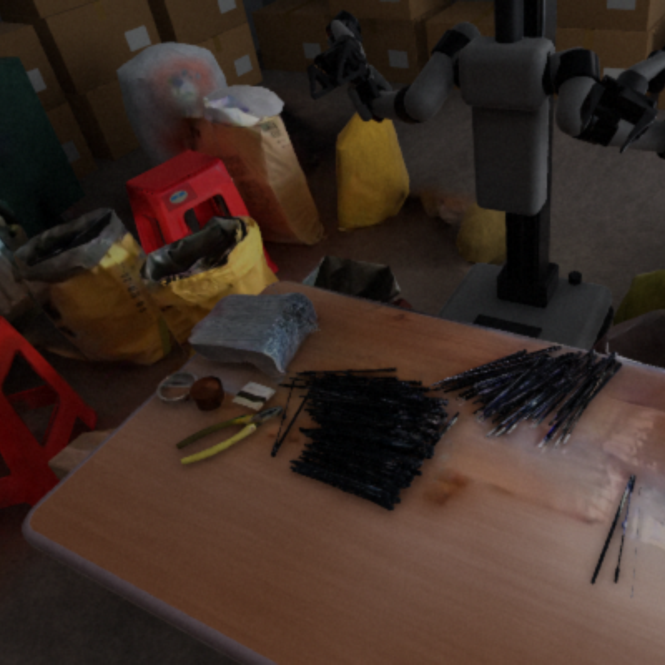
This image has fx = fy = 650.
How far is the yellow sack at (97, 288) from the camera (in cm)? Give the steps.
Actual span ≈ 54.8 cm
Endpoints: (59, 224), (144, 365)
Span in the image = √((144 − 59)² + (365 − 224)²) = 165 px
Depth = focal length × actual span ÷ span in the image = 650 × 54.8 ÷ 165 = 215.9 cm
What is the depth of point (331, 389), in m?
1.165
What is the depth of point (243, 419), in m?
1.151
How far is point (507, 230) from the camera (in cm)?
182.3
